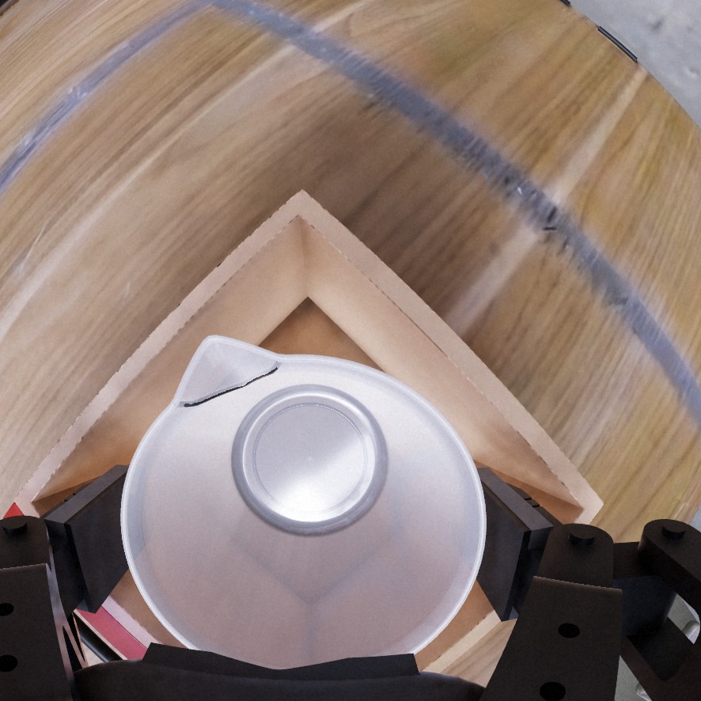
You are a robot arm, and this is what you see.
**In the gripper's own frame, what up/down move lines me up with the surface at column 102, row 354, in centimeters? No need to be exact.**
up by 3

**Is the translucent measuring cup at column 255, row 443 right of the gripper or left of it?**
left

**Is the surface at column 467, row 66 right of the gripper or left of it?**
right

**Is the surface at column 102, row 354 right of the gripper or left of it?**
left

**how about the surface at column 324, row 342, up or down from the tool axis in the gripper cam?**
up

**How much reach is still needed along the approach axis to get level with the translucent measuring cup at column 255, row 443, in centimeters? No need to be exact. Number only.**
6

